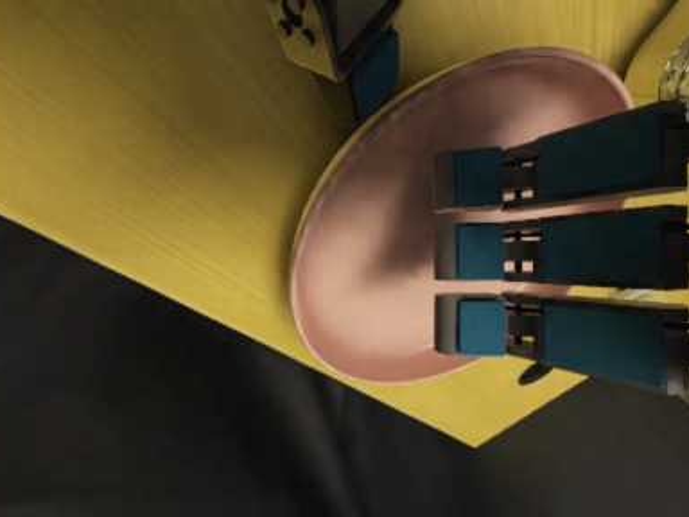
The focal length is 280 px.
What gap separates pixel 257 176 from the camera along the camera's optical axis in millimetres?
131

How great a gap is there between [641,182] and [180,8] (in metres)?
0.158

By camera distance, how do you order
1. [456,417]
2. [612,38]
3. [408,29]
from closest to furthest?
1. [408,29]
2. [612,38]
3. [456,417]

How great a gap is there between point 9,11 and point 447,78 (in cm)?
13.5

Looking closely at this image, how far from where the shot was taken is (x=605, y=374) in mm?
92

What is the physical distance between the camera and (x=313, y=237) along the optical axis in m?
0.147

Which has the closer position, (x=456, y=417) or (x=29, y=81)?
(x=29, y=81)

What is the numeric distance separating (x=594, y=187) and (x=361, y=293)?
12.6cm

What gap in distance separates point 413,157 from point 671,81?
14.9 centimetres

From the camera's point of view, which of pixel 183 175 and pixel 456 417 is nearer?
pixel 183 175

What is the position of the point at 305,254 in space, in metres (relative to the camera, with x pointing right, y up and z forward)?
(-0.020, 0.002, 0.149)

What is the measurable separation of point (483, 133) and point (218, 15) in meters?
0.126

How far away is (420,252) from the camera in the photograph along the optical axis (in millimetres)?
179

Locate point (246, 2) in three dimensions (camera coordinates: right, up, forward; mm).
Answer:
(-33, 87, 98)

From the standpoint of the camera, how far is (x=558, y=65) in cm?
11.4

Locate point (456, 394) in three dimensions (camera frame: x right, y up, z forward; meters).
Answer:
(0.133, -0.159, 0.328)

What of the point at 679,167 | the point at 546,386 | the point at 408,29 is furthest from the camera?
the point at 546,386

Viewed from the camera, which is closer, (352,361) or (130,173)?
(130,173)

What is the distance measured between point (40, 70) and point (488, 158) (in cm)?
15.9

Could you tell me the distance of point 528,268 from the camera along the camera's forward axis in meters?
0.218

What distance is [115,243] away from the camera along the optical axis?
0.130 meters

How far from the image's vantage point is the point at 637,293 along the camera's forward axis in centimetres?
28.5

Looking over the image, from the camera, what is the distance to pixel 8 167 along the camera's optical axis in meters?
0.106
